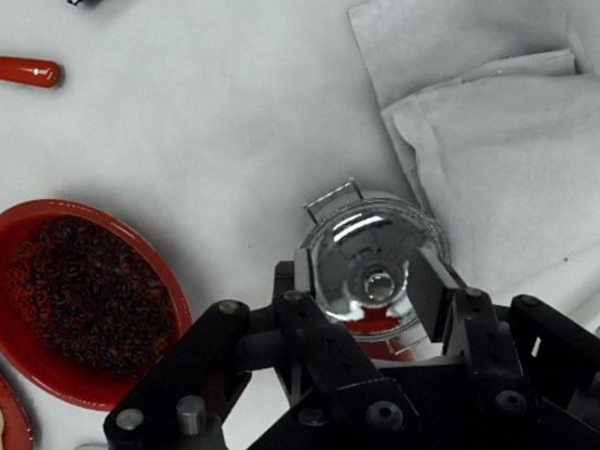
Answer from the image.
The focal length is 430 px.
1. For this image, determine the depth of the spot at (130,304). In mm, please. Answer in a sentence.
From where the picture was taken, the spot at (130,304) is about 265 millimeters away.
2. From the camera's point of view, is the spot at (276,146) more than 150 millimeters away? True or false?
true
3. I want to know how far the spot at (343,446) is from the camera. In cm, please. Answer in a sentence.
The distance between the lens and the spot at (343,446) is 7.3 centimeters.
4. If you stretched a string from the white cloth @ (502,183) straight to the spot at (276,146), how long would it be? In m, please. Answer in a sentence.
Measured in 3D, the distance from the white cloth @ (502,183) to the spot at (276,146) is 0.146 meters.
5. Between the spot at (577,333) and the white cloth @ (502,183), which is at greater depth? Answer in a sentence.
Depth comparison of the spot at (577,333) and the white cloth @ (502,183): the farther is the white cloth @ (502,183).
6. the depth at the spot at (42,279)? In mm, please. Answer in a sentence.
The distance from the camera to the spot at (42,279) is 257 millimeters.
